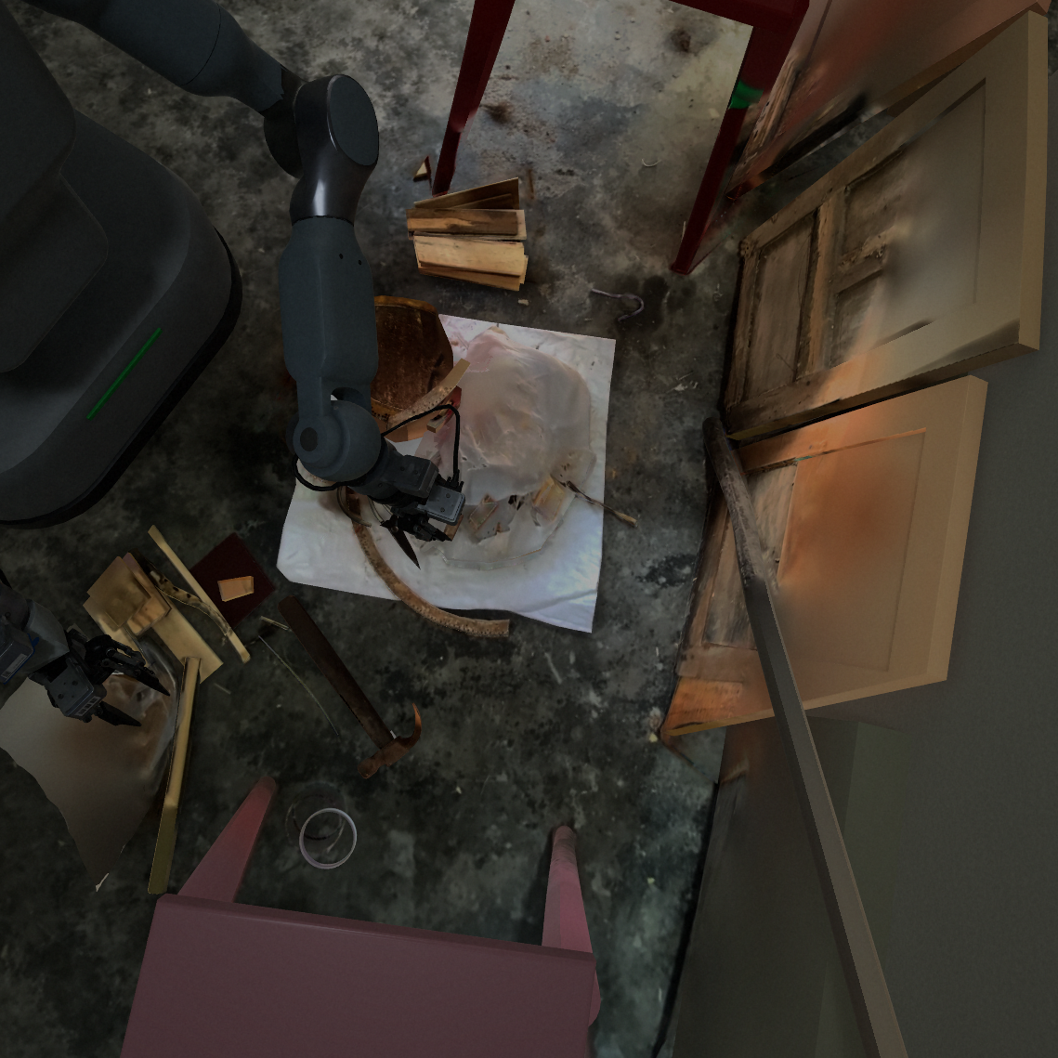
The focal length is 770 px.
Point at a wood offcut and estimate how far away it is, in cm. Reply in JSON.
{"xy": [113, 584], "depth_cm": 119.3}
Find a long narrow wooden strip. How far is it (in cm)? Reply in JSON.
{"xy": [181, 763], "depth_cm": 115.4}
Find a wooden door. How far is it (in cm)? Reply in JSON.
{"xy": [902, 254], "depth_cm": 99.6}
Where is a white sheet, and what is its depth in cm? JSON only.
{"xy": [551, 575], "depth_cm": 126.4}
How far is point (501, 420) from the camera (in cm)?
120.0
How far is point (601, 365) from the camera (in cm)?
134.1
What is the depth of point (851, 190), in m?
1.131
